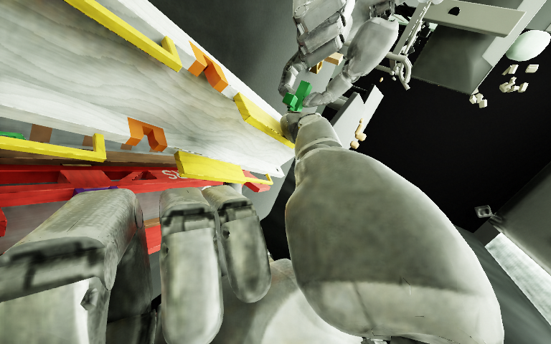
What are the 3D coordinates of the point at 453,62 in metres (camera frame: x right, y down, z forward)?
(0.730, -0.450, 0.770)

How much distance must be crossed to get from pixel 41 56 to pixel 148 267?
0.269 feet

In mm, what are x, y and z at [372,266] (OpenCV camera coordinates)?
(20, 19, 38)

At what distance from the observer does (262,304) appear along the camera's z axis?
0.216 feet

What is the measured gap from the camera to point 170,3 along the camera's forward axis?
16.9cm

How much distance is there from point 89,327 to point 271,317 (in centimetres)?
4.8

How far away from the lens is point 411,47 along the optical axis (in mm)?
841

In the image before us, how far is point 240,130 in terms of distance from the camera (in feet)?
0.47

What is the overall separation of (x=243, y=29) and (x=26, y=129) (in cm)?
23.4

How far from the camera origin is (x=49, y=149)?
65 millimetres

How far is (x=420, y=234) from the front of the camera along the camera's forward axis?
38 mm

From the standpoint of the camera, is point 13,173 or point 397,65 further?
point 397,65

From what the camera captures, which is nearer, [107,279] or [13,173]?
[107,279]

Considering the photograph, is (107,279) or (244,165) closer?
(107,279)

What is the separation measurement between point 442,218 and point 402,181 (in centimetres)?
1.2

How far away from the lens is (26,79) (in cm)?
6.7

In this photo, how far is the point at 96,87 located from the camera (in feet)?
0.26
